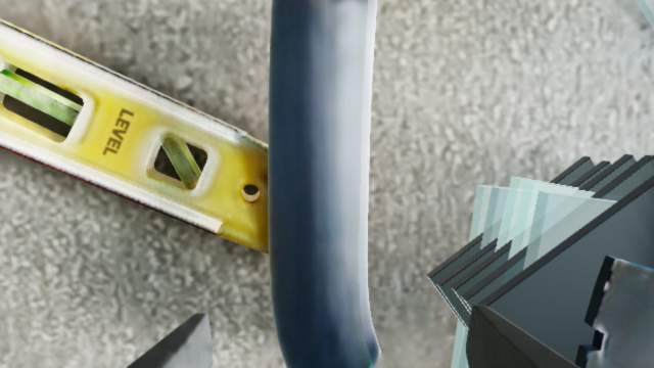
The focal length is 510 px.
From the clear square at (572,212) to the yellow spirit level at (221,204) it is 136 mm.
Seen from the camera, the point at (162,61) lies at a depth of 213 mm.
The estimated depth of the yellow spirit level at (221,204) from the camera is 208 mm.
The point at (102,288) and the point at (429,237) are 150 mm apart.
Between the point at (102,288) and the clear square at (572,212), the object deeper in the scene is the point at (102,288).
